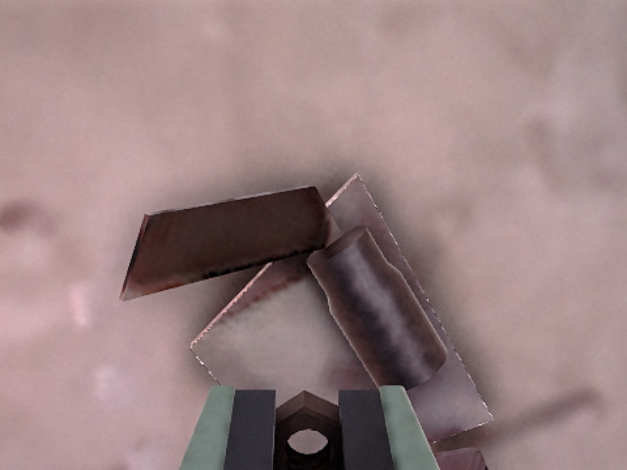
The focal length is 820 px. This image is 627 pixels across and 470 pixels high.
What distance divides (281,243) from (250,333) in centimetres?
2.9

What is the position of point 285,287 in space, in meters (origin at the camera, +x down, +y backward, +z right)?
(0.013, -0.208, -0.007)

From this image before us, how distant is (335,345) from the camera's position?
0.213 meters

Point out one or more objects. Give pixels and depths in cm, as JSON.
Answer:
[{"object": "steel socket", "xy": [361, 303], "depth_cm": 19.3}]

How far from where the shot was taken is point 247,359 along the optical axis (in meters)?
0.213

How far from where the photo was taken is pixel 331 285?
19.5 centimetres

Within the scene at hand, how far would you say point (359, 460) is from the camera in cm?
13.0

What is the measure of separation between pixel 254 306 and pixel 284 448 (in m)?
0.065

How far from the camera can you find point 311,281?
0.208 meters

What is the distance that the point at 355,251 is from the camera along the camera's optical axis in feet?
0.631

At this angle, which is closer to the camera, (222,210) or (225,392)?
(225,392)

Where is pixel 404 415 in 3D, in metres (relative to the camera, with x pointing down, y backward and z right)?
(0.031, -0.141, 0.016)

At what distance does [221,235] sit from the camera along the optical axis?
18.6cm

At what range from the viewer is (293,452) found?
0.155 meters

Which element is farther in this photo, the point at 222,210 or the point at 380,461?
the point at 222,210

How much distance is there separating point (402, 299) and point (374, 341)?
0.012 m

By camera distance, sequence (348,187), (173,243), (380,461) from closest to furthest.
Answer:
(380,461)
(173,243)
(348,187)

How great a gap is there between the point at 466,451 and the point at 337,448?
77mm
